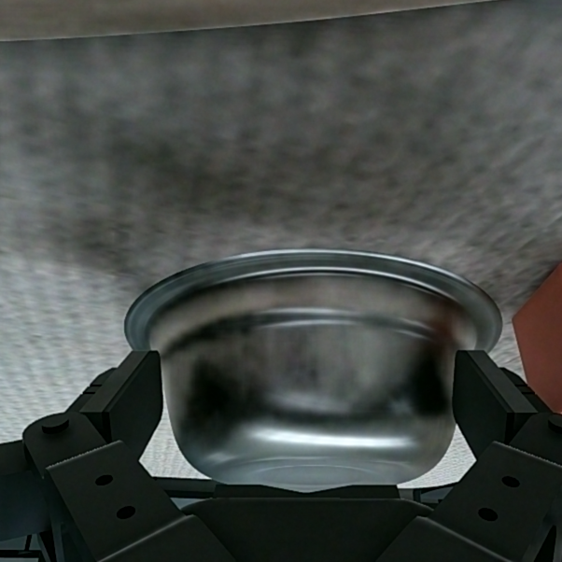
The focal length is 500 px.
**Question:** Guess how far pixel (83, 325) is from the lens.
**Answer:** 168 mm

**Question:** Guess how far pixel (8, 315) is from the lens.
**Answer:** 161 mm

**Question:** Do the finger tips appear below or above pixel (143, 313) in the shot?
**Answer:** below

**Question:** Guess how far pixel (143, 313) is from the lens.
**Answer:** 157 mm

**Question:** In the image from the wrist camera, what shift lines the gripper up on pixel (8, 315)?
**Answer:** left: 97 mm; up: 13 mm

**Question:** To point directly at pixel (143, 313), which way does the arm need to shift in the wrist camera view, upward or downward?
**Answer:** up

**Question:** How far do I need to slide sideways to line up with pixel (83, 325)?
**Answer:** left: 76 mm

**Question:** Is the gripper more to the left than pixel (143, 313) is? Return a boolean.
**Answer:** false

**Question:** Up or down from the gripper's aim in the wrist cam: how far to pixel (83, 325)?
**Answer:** up: 7 mm

